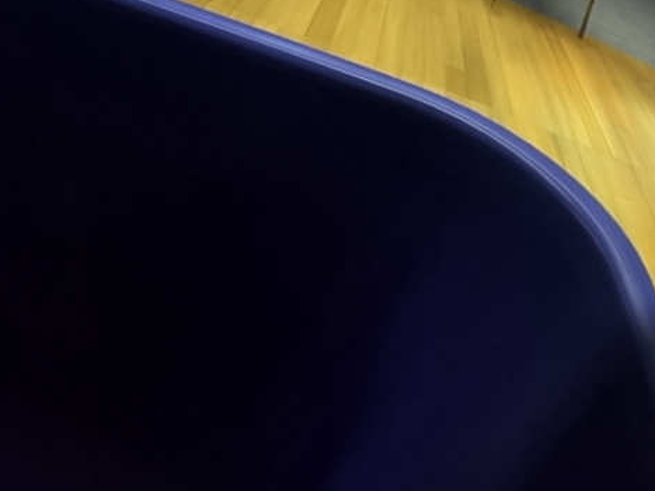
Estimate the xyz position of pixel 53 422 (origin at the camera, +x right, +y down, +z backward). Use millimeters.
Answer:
(-165, 109, -348)

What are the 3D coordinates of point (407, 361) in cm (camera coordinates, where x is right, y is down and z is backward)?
(3.1, 4.7, -25.1)

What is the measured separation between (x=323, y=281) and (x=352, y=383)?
0.176 ft

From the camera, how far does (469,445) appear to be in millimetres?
213

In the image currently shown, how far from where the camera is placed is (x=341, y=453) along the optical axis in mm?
297

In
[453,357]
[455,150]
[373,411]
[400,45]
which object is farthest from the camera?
[400,45]

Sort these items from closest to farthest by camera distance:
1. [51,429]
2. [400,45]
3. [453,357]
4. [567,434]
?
1. [567,434]
2. [453,357]
3. [51,429]
4. [400,45]

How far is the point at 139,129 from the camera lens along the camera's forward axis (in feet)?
0.727

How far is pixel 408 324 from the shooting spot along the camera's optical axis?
0.803 ft

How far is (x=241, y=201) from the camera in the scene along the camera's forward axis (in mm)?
234

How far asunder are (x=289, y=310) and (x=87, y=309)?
9.8 centimetres

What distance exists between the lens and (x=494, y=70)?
156.3cm

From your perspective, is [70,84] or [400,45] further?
[400,45]

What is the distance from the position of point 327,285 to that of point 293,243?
0.023m

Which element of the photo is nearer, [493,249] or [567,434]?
[567,434]

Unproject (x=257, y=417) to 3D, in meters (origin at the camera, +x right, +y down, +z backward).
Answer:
(-0.037, 0.087, -0.312)

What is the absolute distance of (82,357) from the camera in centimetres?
30.5

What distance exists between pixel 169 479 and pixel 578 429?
0.924 feet

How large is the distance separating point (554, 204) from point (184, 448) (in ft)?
0.821

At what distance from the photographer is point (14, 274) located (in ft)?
0.910

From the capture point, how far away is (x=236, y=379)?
0.296 meters

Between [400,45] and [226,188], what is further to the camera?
[400,45]

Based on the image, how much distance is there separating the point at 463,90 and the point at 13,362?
1.264 m
